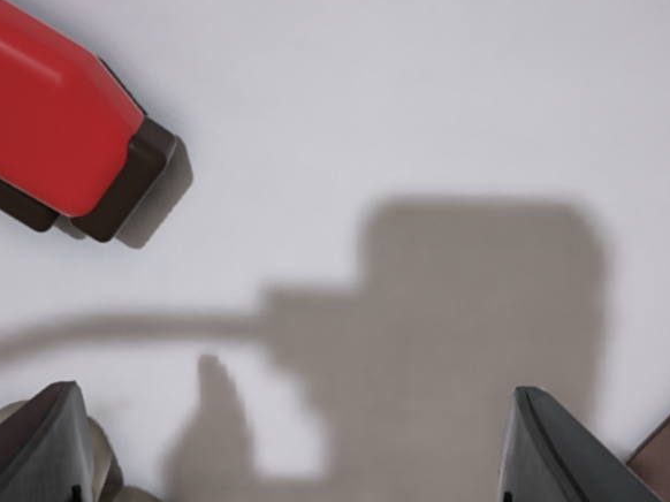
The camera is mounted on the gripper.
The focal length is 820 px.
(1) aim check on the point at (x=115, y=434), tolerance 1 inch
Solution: Nope.
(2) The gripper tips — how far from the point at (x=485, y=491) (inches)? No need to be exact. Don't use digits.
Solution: Four inches.
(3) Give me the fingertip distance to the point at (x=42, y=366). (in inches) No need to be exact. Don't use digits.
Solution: Three inches.
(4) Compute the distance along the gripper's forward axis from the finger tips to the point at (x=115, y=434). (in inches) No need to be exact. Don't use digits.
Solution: Two inches.
